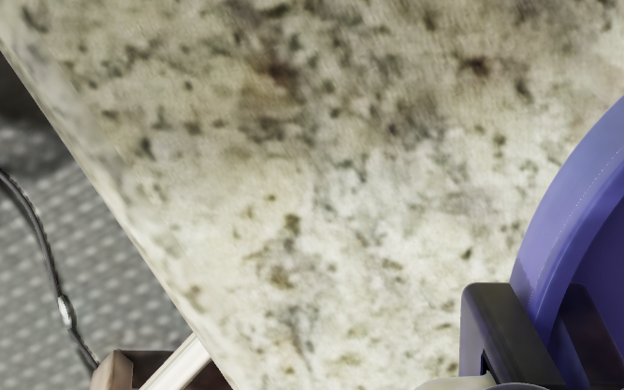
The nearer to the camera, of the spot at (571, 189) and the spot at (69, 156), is the spot at (571, 189).
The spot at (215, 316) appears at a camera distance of 318 millimeters.
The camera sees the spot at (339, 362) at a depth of 324 millimeters.
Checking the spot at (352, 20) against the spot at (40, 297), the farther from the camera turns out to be the spot at (40, 297).
